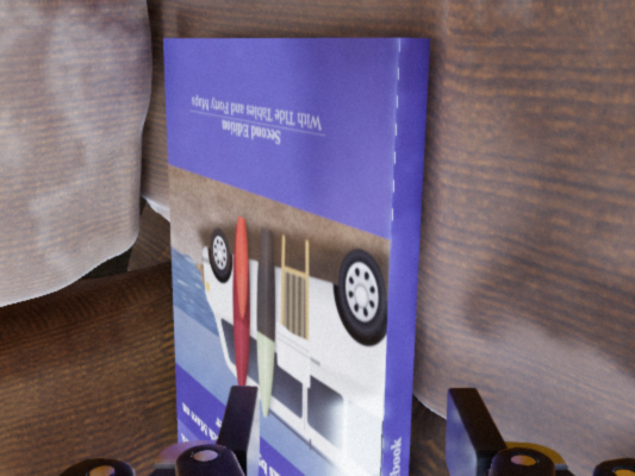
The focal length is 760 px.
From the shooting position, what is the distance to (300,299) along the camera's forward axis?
0.244 metres

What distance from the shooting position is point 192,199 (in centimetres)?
30.6

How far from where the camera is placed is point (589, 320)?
17.0cm

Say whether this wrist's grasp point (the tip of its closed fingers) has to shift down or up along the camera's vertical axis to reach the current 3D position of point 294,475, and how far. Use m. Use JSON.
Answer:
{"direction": "down", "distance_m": 0.036}

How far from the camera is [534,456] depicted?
0.485 feet

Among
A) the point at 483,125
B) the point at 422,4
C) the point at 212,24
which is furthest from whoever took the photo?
the point at 212,24

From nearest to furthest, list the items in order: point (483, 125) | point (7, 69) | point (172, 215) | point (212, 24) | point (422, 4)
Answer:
point (483, 125) → point (422, 4) → point (7, 69) → point (212, 24) → point (172, 215)

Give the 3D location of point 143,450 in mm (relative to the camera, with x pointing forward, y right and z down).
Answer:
(351, -81, 99)

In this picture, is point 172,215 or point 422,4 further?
point 172,215

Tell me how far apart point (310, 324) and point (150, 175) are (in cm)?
15.0

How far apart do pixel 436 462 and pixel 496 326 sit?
0.186ft

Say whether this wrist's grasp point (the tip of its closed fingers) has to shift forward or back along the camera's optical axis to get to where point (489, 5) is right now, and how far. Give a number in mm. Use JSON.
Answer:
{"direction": "back", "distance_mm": 23}

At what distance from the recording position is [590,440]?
19.3cm

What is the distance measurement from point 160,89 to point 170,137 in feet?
0.119

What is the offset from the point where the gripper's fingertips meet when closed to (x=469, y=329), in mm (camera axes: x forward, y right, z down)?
(16, 34, -21)

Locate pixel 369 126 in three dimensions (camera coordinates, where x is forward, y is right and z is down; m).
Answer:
(0.202, 0.014, -0.030)

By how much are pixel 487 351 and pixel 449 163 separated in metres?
0.057

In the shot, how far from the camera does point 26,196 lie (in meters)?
0.306

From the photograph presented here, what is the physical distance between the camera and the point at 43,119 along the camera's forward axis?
0.953 ft

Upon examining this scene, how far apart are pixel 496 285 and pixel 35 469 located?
0.229 metres

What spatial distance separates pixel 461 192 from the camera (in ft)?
0.626

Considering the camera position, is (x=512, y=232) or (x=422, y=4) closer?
(x=512, y=232)

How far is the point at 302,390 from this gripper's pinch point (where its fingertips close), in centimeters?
5.7

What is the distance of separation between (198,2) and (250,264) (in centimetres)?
11.2

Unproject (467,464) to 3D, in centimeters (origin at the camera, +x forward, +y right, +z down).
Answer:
(16.5, 3.3, 4.9)

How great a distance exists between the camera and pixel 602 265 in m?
0.161
